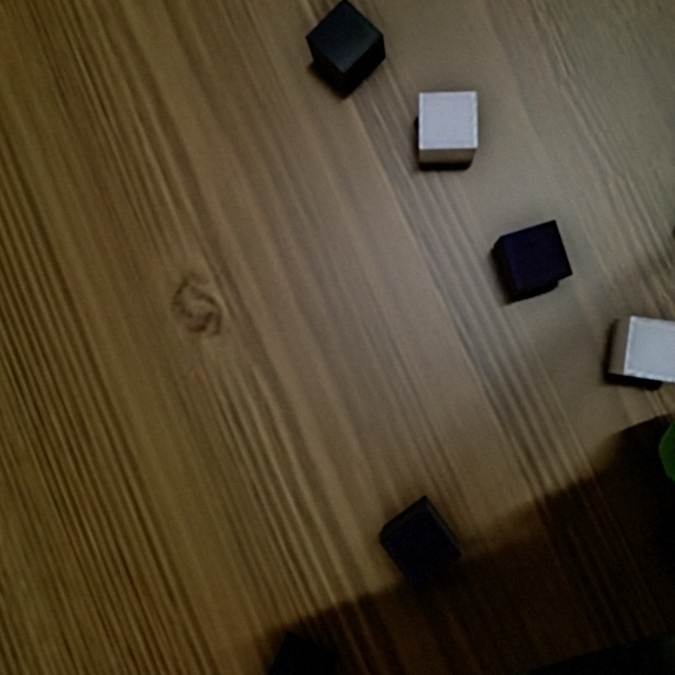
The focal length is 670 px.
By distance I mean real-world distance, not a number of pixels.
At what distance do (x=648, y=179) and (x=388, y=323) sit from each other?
0.193ft

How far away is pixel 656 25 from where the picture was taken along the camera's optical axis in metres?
0.131

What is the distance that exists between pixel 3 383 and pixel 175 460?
41 millimetres

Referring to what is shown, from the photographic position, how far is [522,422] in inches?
5.23

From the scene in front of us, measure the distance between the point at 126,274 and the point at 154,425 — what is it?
0.032 m

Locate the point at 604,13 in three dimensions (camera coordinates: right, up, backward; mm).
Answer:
(54, 66, -132)

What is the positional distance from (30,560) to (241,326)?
0.066 metres

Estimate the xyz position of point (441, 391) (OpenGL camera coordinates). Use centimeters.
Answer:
(2.1, -1.1, -13.5)

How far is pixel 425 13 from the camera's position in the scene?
0.136 m

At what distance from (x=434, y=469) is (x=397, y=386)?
1.8cm

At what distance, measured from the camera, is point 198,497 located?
14.0 centimetres

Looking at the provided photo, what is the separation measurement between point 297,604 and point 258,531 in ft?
0.053

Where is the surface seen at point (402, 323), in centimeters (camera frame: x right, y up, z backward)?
(1.3, 0.3, -13.6)

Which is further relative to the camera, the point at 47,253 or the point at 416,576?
the point at 47,253

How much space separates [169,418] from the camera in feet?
0.463

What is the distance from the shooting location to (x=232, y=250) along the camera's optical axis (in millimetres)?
140

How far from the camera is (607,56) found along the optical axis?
132 mm

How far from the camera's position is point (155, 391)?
14.2 centimetres

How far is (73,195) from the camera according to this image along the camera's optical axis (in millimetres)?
144
